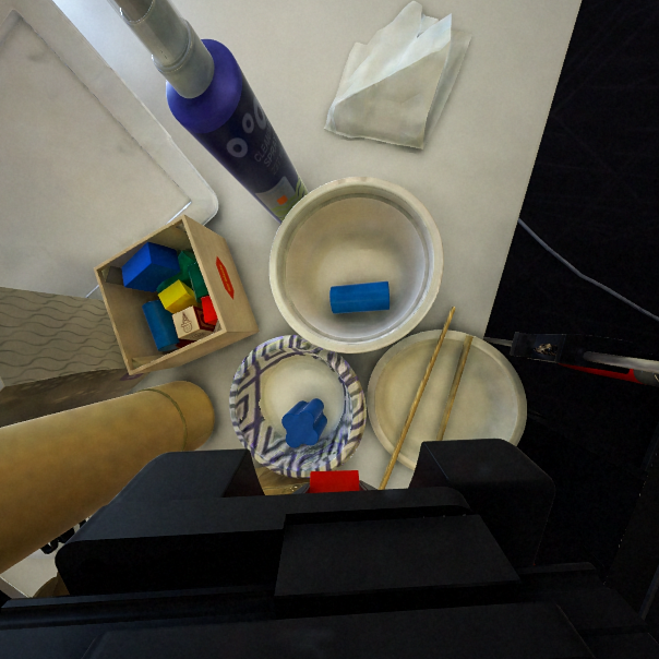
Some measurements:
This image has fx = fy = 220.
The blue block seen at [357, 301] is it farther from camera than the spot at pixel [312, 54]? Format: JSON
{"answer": false}
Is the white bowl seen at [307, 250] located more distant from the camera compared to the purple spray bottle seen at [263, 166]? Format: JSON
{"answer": true}
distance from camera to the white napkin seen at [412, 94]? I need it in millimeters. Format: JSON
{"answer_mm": 216}
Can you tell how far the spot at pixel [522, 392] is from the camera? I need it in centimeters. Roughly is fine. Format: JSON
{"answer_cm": 20}
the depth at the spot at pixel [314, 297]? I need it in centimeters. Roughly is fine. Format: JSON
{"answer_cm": 25}
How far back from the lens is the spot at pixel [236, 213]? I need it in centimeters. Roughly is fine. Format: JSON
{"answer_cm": 29}
